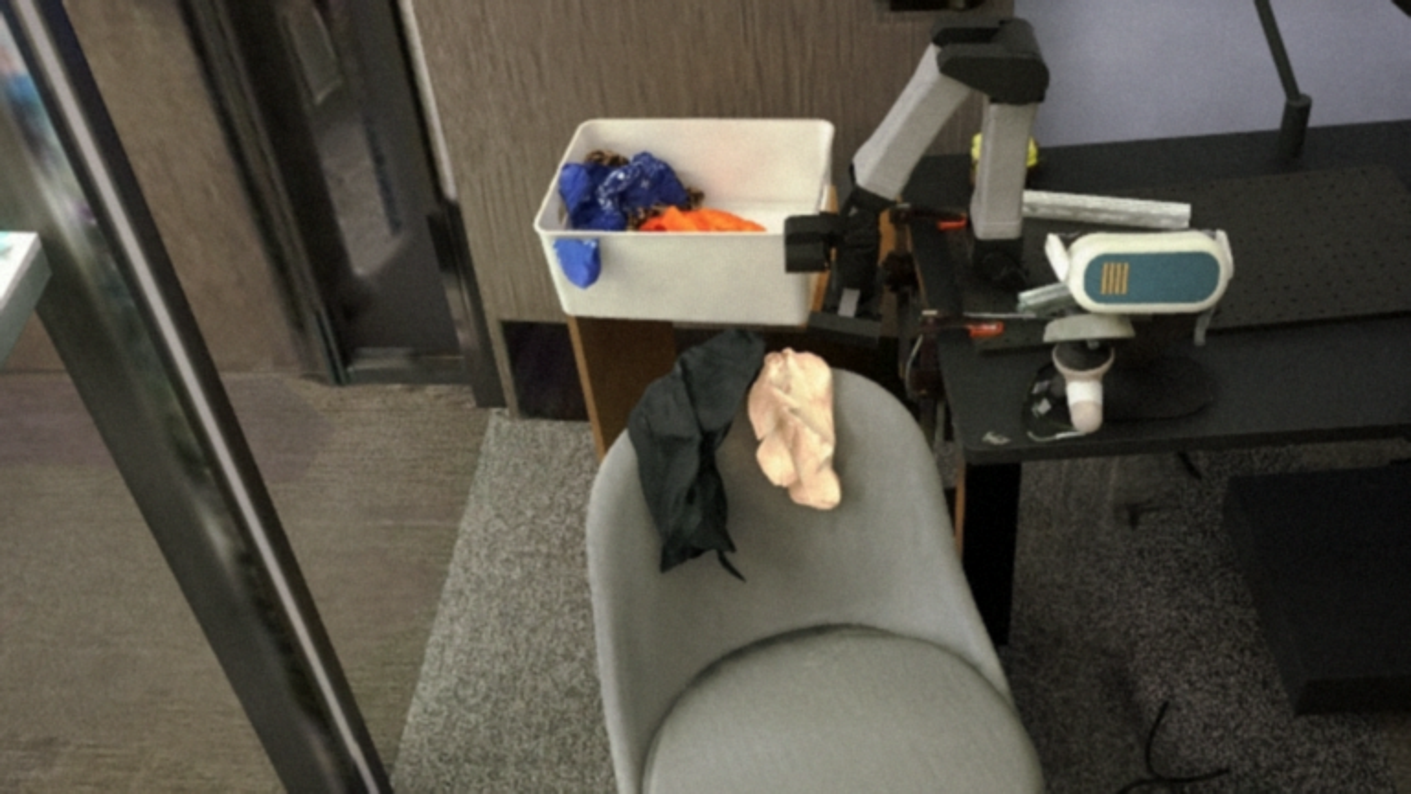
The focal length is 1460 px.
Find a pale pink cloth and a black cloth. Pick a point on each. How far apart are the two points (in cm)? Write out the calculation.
Pale pink cloth: at (801, 425), depth ~ 170.9 cm
Black cloth: at (658, 432), depth ~ 168.6 cm
Difference in the image plane ~ 16.7 cm
Depth difference = 170.9 - 168.6 = 2.3 cm
Straight-line distance = sqrt(difference in the image plane**2 + depth difference**2) = sqrt(16.7**2 + 2.3**2) = 16.9 cm
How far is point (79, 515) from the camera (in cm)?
284.0
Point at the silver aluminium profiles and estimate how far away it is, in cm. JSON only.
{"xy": [1048, 204], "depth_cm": 194.5}
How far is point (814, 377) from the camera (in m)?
1.715
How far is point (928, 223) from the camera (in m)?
1.997
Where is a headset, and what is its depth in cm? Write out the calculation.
Position in the image: (1119, 272)
Edges: (1054, 270), (1232, 270)
Apparent span = 1232 - 1054 = 178 px
True span ~ 18.5 cm
Distance from the camera = focal length * true span / apparent span = 1460 * 18.5 / 178 = 151.7 cm
